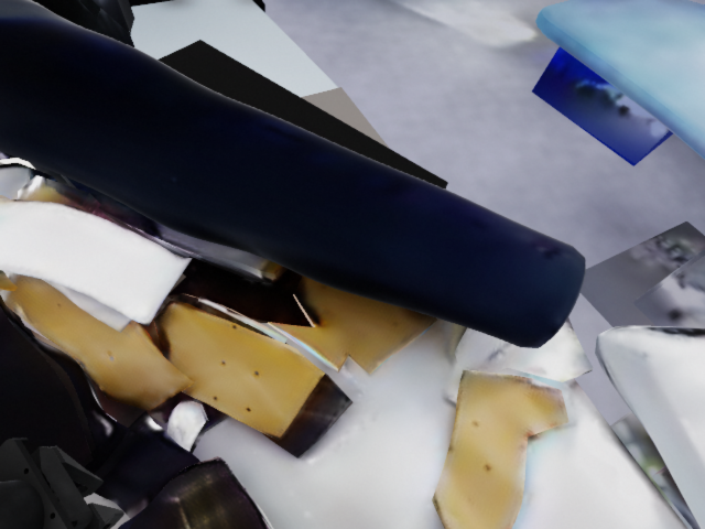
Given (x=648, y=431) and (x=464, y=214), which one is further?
(x=648, y=431)

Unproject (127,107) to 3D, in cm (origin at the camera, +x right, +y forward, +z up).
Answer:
(-23.5, 50.4, 16.4)

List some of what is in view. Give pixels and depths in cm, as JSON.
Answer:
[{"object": "tan scrap", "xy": [505, 421], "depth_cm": 59.6}, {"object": "large dark fabric roll", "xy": [522, 290], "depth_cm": 48.5}]

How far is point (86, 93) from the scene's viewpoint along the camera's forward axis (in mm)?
503

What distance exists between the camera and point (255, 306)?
1.885 ft

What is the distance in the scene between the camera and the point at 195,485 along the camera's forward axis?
0.51m

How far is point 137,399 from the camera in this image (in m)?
0.53

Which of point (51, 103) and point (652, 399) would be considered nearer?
point (51, 103)

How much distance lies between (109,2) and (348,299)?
29.28 inches

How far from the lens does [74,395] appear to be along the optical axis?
1.692ft

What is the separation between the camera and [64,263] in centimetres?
53.8

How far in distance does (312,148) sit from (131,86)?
20.2 centimetres

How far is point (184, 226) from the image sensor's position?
532 millimetres

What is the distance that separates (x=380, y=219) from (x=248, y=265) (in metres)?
0.20

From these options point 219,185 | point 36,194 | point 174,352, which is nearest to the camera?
point 219,185

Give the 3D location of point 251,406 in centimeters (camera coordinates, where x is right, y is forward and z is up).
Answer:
(-11.1, 53.1, -15.6)

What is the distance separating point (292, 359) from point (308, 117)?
42.1 cm

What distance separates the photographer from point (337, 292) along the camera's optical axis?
0.64m
